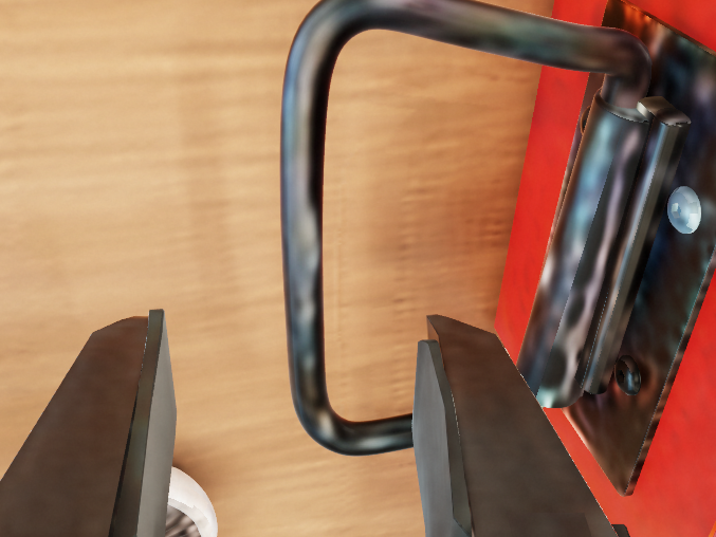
Q1. gripper axis vs point (515, 202): inside 0.03 m? (Y/N)
A1. N.

Q2. Determine the left-right offset of point (554, 79) from the fingertips.
A2. Right: 0.054 m.

Q3. What distance is point (180, 250) from the robot's fingertips?
A3. 0.070 m.

Q4. Camera-to-point (515, 202) range?
A4. 0.204 m.

